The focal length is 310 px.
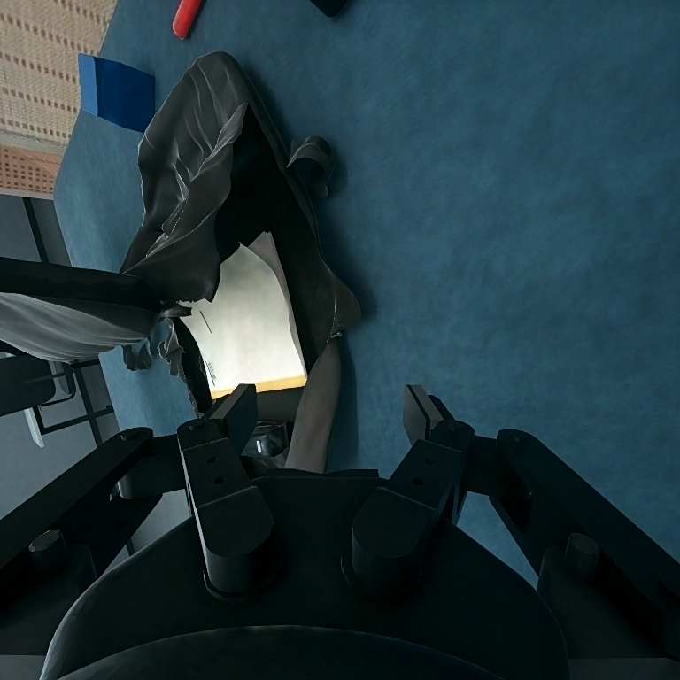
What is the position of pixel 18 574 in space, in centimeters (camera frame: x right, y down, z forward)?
(-6.1, 4.5, 5.9)

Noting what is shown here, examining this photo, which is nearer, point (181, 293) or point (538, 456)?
point (538, 456)

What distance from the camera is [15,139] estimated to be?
2.098 ft

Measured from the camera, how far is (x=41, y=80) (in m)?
0.582

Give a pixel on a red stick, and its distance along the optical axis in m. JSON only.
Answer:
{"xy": [181, 17], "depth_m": 0.301}

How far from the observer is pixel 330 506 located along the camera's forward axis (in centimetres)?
7.2

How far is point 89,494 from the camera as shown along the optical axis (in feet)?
0.247

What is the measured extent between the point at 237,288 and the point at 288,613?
31.5 centimetres

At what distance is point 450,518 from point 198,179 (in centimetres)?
23.0

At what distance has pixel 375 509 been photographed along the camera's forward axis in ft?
0.197

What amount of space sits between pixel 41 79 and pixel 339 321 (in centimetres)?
80.9

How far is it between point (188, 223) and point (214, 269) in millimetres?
61

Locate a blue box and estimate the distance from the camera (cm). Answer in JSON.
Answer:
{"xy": [104, 96], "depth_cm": 35.4}

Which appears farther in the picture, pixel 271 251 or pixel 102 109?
pixel 102 109

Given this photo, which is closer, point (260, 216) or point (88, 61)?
point (260, 216)

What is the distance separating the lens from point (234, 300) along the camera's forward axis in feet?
1.116

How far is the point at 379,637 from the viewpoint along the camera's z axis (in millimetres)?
27

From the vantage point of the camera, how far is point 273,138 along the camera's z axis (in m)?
0.242

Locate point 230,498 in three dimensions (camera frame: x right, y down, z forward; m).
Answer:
(-0.022, 0.032, 0.063)
